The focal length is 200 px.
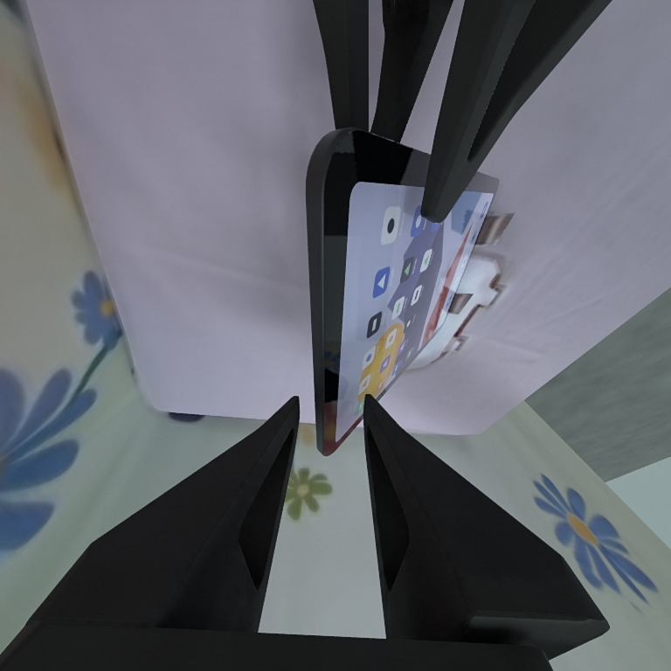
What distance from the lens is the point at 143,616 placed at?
0.027 meters

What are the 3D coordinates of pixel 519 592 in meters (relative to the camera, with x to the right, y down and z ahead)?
(0.025, 0.035, 0.028)

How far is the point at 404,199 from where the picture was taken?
6.8cm

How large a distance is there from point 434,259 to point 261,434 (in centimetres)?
12.2

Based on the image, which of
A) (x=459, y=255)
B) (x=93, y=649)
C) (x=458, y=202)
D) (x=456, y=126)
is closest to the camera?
(x=93, y=649)

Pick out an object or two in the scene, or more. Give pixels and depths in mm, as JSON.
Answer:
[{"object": "small tablet", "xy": [375, 232], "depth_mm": 63}]

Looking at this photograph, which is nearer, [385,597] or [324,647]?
[324,647]

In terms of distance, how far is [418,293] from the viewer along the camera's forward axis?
0.120 metres

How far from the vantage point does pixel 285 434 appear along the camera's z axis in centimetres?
8.0

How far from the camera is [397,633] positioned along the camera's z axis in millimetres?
53

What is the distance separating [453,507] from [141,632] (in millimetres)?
50

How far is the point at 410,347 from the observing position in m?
0.159

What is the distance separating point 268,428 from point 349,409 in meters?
0.050

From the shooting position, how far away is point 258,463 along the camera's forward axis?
0.182ft

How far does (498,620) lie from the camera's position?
0.088ft

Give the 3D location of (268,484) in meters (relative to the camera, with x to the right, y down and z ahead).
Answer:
(-0.027, 0.059, 0.082)

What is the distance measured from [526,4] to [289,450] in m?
0.134

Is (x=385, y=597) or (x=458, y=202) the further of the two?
(x=458, y=202)
